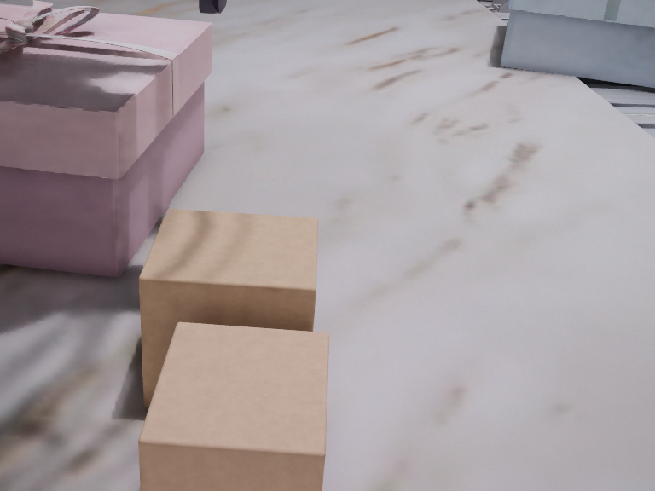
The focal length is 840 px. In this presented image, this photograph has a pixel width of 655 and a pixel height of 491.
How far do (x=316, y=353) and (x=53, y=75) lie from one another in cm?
18.7

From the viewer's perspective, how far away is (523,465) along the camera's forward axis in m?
0.26

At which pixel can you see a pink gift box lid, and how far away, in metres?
[37, 111], 0.305 metres

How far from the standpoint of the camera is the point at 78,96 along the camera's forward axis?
314mm

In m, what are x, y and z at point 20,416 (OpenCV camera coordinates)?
(-0.096, 0.053, 0.259)

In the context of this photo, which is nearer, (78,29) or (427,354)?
(427,354)

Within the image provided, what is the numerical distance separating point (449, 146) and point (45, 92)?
0.26 metres

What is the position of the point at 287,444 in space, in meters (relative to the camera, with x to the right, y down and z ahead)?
(-0.009, 0.044, 0.185)

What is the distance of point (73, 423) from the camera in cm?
25.8

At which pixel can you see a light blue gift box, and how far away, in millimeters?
(548,49), 649 millimeters

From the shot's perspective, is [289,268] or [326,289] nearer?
[289,268]

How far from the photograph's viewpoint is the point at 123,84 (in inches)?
13.02

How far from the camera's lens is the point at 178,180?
41.4 centimetres

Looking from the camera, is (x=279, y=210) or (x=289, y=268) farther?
(x=279, y=210)

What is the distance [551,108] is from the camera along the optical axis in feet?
1.90

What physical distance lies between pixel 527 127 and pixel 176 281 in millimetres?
352

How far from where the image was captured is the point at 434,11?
83.9 cm

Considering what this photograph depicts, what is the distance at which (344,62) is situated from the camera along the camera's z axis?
2.129ft

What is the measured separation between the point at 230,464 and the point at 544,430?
0.13 m
